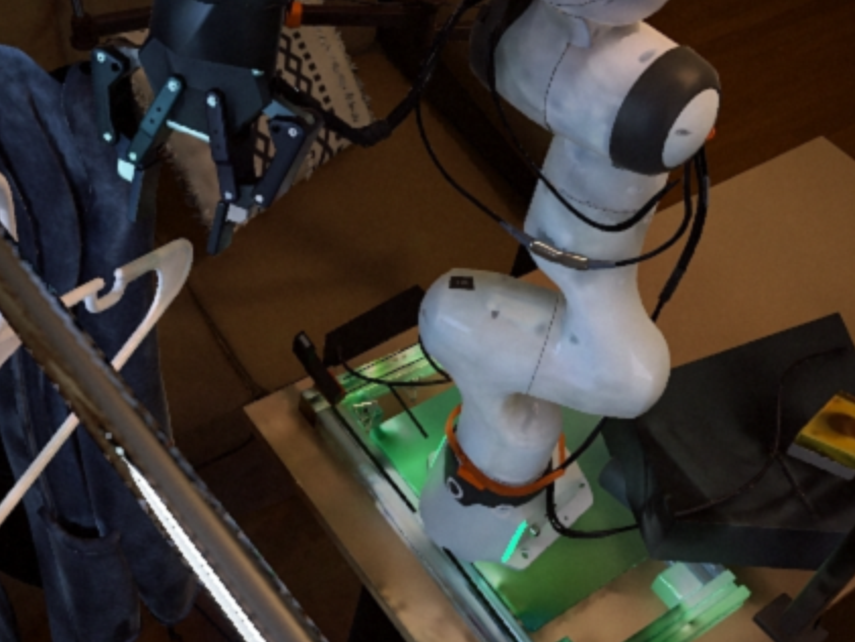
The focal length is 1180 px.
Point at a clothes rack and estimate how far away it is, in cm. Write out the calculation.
Position in the image: (37, 322)
Edge pixels: (111, 466), (160, 428)
Apparent size = √((160 - 111)² + (466 - 428)²) = 62 px
True size ≈ 2.2 cm
Distance from the camera = focal length × true size / apparent size = 1180 × 2.2 / 62 = 41.9 cm
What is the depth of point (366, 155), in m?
2.334
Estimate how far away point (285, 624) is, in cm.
37.8
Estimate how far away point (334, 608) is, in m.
2.190
